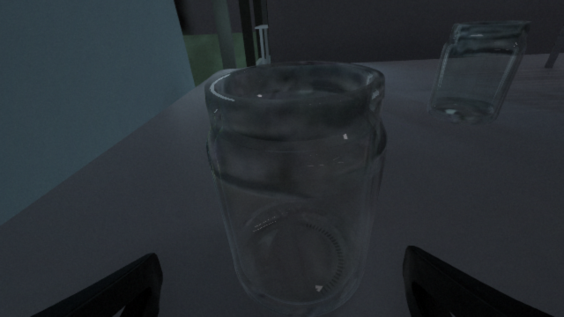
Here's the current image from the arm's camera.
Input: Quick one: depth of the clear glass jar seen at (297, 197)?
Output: around 3.0 in
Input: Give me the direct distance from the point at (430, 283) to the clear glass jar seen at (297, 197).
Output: around 1.9 in
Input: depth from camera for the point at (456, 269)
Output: around 2.9 in
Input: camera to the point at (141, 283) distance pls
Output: around 3.2 in
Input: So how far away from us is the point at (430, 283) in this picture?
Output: around 2.9 in
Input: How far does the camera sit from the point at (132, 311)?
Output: around 3.3 in
